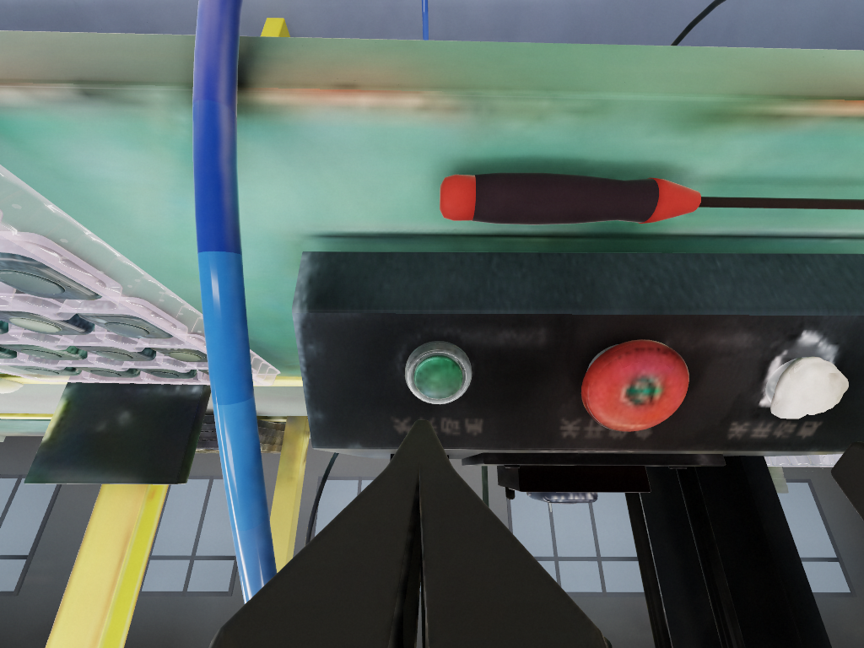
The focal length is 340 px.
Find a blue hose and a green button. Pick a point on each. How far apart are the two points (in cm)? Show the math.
Blue hose: at (211, 238), depth ≈ 8.0 cm
Green button: at (431, 375), depth ≈ 13.8 cm
Gap in the image plane ≈ 6.7 cm
Depth gap = 13.8 − 8.0 = 5.8 cm
Distance = √(gap in the image plane² + depth gap²) = √(6.7² + 5.8²) = 8.9 cm
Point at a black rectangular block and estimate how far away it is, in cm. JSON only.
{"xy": [136, 422], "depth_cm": 34.8}
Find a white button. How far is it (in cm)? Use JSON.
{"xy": [814, 380], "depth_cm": 13.4}
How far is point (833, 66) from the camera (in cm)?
10.0
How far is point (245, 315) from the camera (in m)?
0.086
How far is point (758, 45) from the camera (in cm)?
72.1
